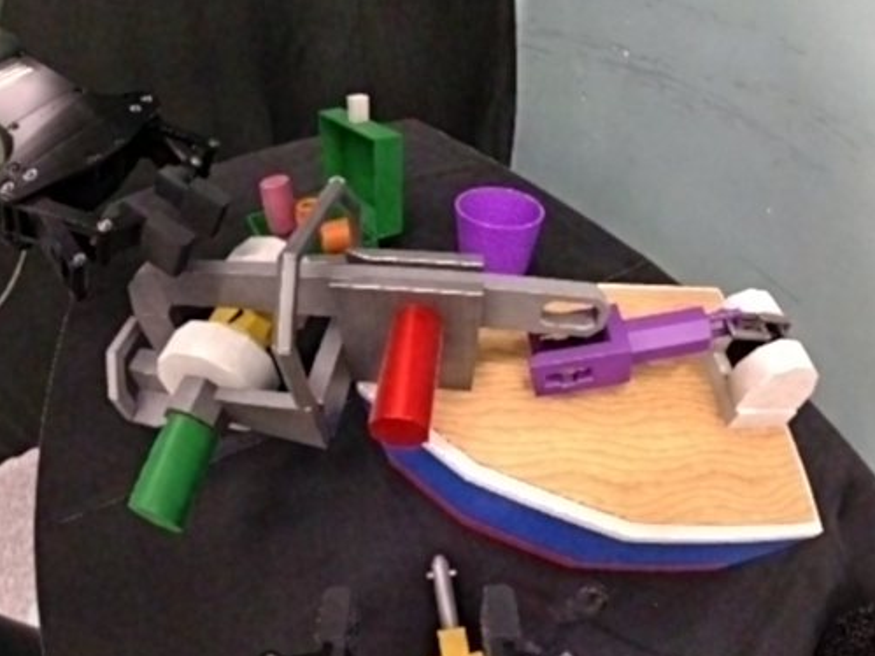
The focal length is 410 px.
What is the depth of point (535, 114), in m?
0.799
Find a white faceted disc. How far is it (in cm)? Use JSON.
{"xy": [204, 358], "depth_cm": 12.4}
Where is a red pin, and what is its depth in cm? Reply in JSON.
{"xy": [409, 416], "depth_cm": 10.0}
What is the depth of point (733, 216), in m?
0.483
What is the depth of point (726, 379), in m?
0.146
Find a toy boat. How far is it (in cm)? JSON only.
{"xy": [682, 437], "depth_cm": 14.3}
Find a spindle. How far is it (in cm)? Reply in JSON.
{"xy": [179, 467], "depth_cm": 11.0}
